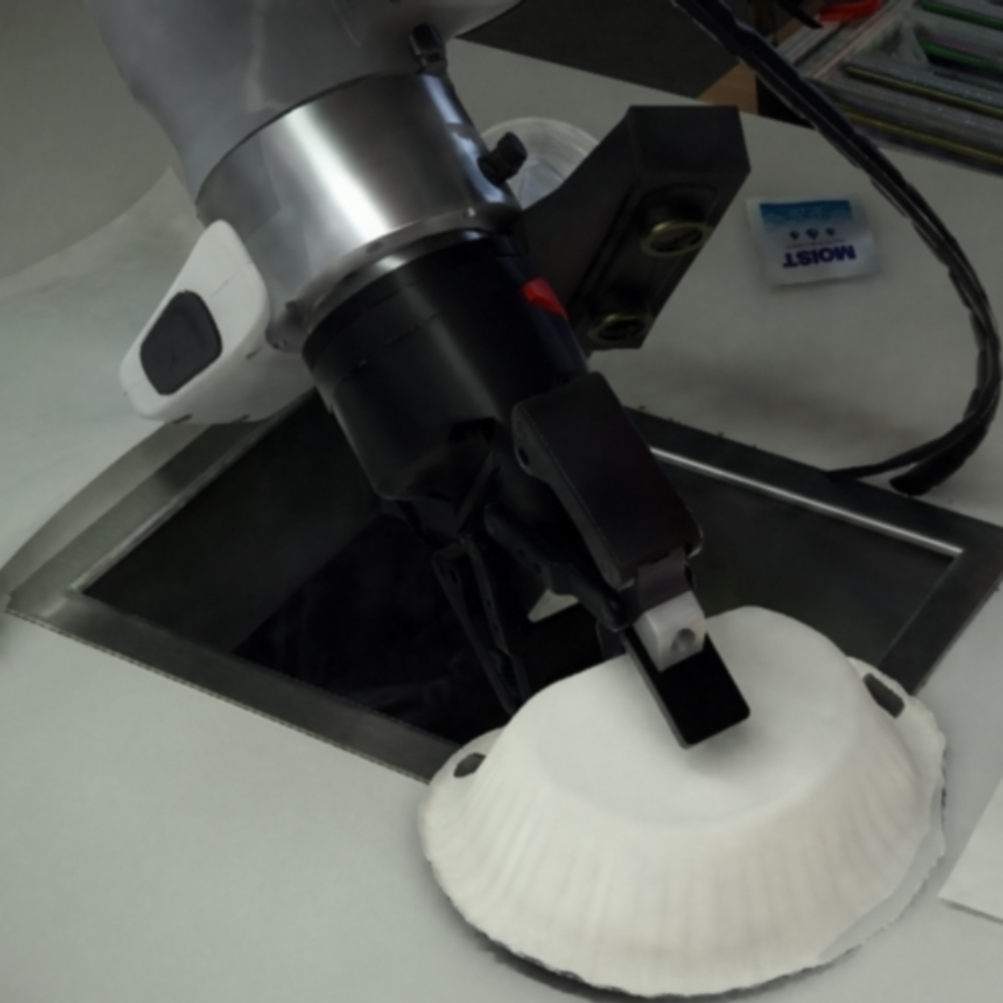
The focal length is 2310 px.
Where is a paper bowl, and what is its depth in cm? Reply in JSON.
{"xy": [674, 908], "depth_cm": 63.4}
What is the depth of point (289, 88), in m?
0.66
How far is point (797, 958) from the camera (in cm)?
64.6
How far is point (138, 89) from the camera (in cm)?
69.3
